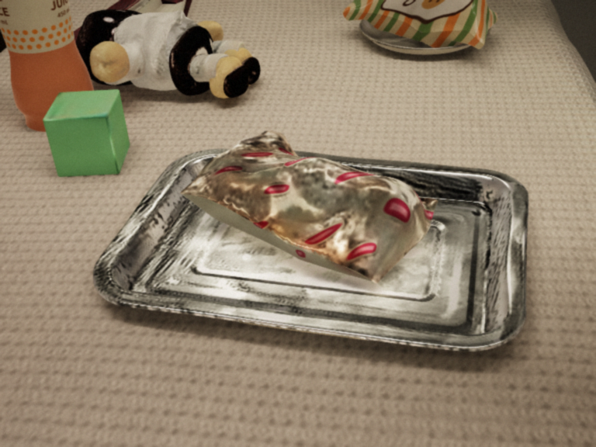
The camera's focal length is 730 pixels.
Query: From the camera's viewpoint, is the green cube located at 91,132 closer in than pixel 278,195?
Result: no
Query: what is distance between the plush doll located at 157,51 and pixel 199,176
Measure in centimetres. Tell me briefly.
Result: roughly 21.7 cm
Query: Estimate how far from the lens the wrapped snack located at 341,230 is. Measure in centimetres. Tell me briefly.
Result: 44.6 cm from the camera.
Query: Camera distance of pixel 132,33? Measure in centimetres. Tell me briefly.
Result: Looks like 66.9 cm.
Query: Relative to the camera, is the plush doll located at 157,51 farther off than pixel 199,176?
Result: yes
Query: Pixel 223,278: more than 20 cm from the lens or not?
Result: yes
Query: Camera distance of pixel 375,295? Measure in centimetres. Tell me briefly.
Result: About 43.9 cm from the camera.
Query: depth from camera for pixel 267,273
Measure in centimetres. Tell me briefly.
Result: The camera is 46.2 cm from pixel 267,273.
